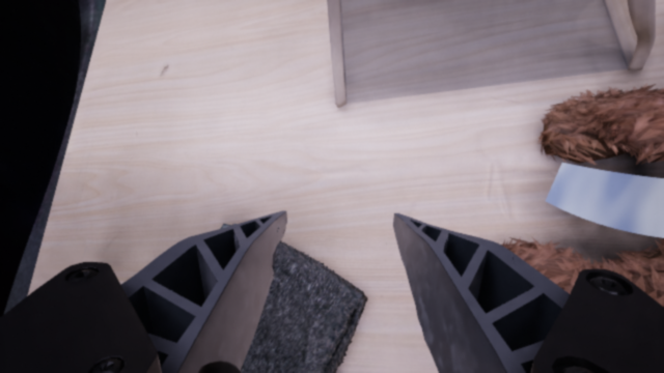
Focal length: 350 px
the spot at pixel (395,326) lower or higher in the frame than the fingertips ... Lower.
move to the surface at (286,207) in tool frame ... 48 mm left; 78 mm down; 180 mm forward.
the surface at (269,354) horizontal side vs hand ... Left.
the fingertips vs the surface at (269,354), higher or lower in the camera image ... Higher.
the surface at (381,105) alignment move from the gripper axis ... 37 mm right; 6 mm up.
